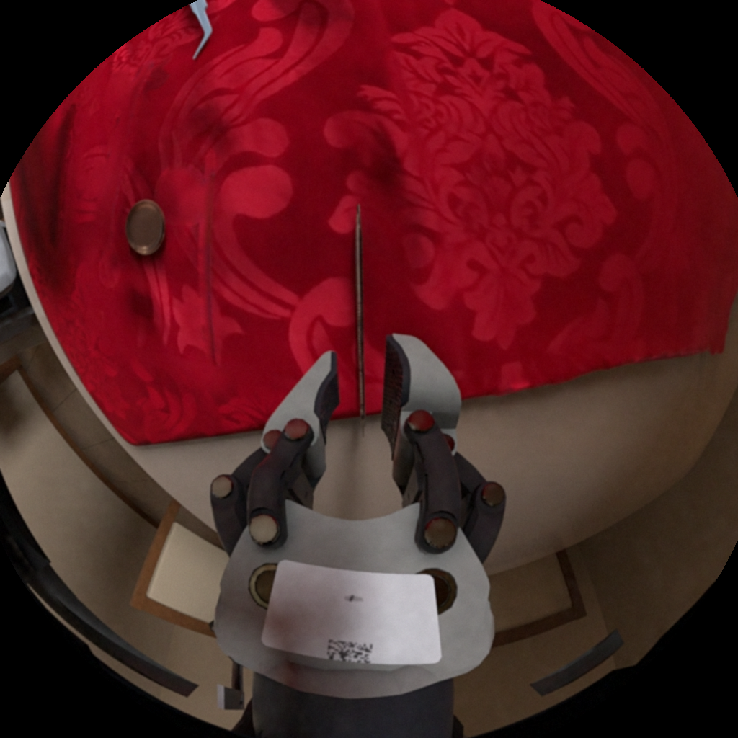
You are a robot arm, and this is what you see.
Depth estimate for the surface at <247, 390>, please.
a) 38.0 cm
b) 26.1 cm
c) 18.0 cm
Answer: c
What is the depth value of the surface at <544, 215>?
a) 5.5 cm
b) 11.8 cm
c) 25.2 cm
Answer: b
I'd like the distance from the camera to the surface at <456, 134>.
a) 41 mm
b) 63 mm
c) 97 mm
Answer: c
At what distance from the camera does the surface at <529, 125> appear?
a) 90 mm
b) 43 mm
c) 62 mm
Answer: a
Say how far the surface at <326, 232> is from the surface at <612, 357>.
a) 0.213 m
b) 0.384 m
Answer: a
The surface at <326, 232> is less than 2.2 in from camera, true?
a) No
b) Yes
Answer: a
